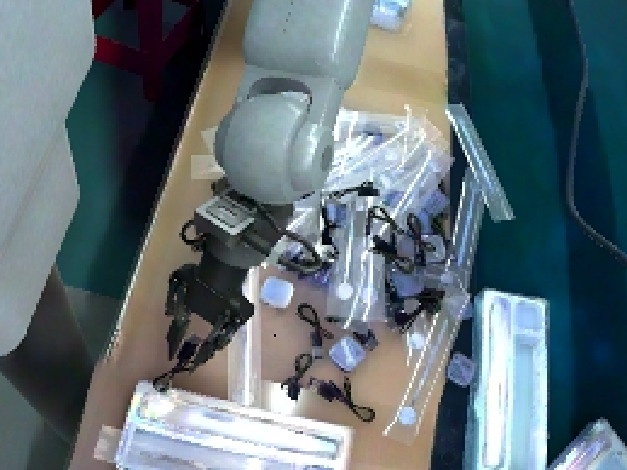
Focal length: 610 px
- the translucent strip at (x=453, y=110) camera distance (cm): 103.4
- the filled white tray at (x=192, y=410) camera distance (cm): 68.3
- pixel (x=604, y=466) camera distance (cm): 74.9
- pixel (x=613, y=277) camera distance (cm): 94.4
